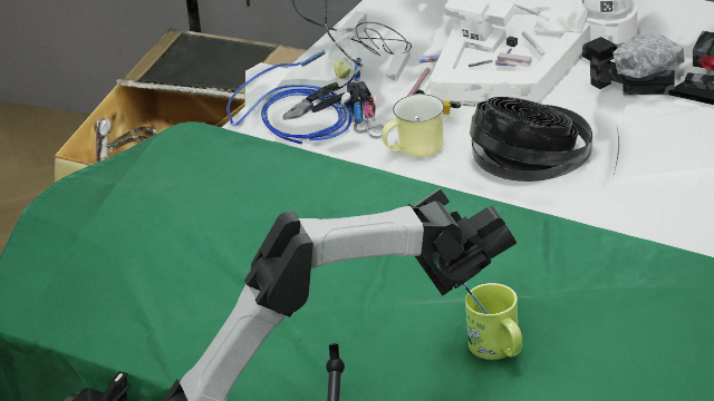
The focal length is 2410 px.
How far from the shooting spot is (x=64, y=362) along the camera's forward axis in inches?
161.00

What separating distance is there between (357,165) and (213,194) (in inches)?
10.79

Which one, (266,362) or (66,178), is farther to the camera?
(66,178)

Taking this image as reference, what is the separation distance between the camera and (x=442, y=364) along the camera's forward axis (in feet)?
13.02

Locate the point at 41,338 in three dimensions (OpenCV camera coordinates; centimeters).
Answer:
(-53.8, 23.5, 411.8)

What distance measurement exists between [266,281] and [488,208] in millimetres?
367

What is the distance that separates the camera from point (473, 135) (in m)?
4.46

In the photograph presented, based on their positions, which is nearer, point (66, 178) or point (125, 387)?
point (125, 387)

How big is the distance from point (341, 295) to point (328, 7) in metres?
1.63

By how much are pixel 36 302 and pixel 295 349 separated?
0.49 meters

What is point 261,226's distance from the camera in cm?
433.9

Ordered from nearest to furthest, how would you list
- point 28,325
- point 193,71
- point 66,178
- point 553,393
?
point 553,393 < point 28,325 < point 66,178 < point 193,71

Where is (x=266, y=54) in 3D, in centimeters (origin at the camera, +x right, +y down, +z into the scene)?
(-19.8, -31.9, 525.3)

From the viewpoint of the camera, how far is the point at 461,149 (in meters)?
4.54

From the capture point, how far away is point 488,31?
15.618 ft

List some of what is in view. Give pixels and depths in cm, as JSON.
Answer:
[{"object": "yellow green mug", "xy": [504, 340], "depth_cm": 395.1}, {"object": "pale yellow mug", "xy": [431, 134], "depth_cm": 449.6}]

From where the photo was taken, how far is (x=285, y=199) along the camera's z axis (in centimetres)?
440.4

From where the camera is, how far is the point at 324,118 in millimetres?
4668
